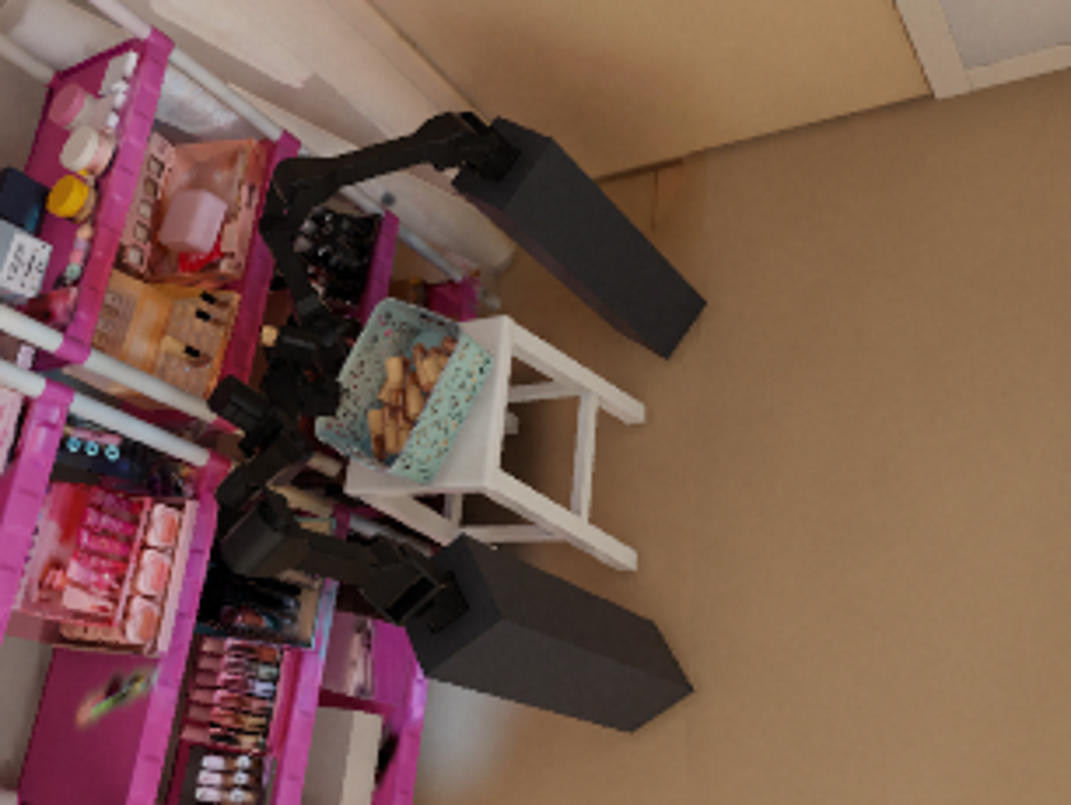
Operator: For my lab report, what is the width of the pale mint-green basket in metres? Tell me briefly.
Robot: Best guess: 0.23 meters.
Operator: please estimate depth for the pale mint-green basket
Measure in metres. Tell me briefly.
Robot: Close to 1.77 meters.
